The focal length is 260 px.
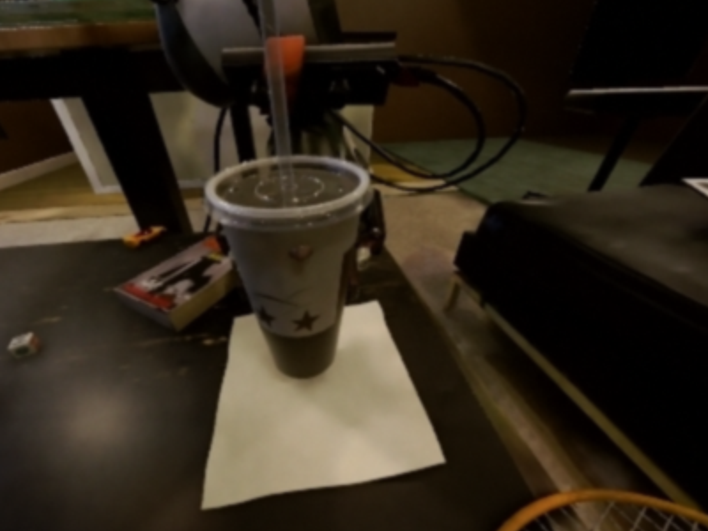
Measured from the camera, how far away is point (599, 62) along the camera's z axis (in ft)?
4.633

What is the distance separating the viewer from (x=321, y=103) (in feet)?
0.753

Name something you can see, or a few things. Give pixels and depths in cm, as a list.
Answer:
- orange badminton racket (641,500): 19.4 cm
- white paper napkin (363,439): 19.9 cm
- drinking straw (275,52): 10.5 cm
- book (165,291): 27.5 cm

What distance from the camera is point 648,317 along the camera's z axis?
0.450 m

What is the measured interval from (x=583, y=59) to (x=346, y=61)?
1.791 m

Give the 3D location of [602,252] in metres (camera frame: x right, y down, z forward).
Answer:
(0.413, -0.023, 0.531)

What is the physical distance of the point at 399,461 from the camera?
19.0cm

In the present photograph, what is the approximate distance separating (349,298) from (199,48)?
280mm

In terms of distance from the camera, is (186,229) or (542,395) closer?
(186,229)

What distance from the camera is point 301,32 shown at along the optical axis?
0.783 feet

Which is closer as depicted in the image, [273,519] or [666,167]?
[273,519]

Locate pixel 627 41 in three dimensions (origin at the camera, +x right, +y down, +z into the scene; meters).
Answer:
(1.165, -0.991, 1.371)

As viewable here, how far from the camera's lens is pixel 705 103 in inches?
31.57

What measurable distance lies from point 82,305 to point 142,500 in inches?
10.38

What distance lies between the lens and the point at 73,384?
202 mm

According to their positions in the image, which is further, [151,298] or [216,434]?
[151,298]

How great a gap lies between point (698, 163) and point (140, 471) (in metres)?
1.233

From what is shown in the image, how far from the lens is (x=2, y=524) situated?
13.0cm
